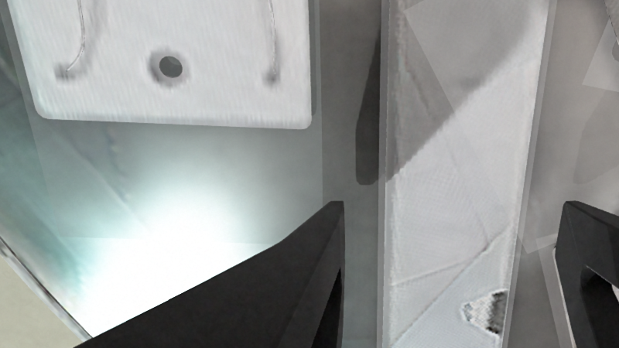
The forward offset of the point at (x=467, y=288) from the gripper's fingertips along the tool axis is 0.9cm.
Counting only the direction the gripper points, the point at (x=34, y=36) is ahead of the jaw tips by 0.9cm.
Distance from the fingertips to the point at (x=83, y=52): 8.1cm.
To reach the point at (x=34, y=36), the hand has to go left.
In the wrist camera image, the vertical offset of the point at (x=467, y=288) from the gripper's pointing line is 2.4cm down.
The left/right displacement of the point at (x=467, y=288) relative to the tool tip is 0.6cm to the right.
